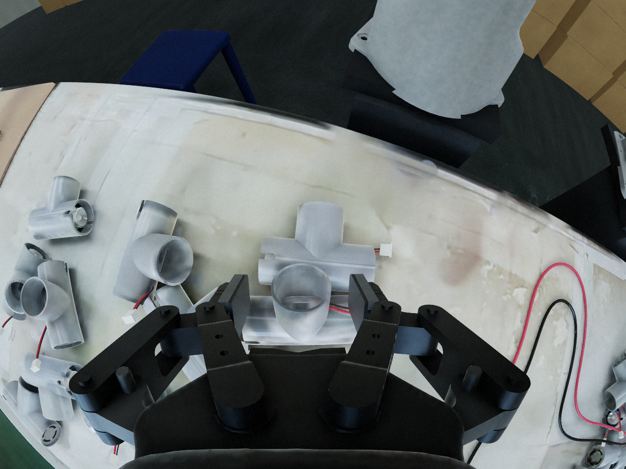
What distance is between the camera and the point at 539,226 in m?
0.220

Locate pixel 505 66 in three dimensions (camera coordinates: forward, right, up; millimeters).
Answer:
(181, 179, 157)

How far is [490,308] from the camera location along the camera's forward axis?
197 millimetres

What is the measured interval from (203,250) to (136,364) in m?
0.137

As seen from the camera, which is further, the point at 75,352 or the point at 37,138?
the point at 37,138

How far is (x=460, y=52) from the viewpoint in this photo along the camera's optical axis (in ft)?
0.554

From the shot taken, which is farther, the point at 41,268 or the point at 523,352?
the point at 523,352

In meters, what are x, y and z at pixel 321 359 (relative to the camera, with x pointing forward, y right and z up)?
(0.079, 0.002, -0.038)

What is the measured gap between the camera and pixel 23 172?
8.54 inches

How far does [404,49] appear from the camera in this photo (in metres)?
0.198

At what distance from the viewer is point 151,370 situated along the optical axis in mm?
79

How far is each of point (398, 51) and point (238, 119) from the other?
0.524ft

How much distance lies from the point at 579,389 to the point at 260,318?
352 millimetres

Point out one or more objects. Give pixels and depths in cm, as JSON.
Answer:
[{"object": "grey housing", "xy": [62, 199], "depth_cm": 18.0}]

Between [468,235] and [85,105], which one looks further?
[85,105]

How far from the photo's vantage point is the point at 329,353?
0.272 feet

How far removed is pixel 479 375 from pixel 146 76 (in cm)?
92.2

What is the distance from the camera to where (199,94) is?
24.5 cm
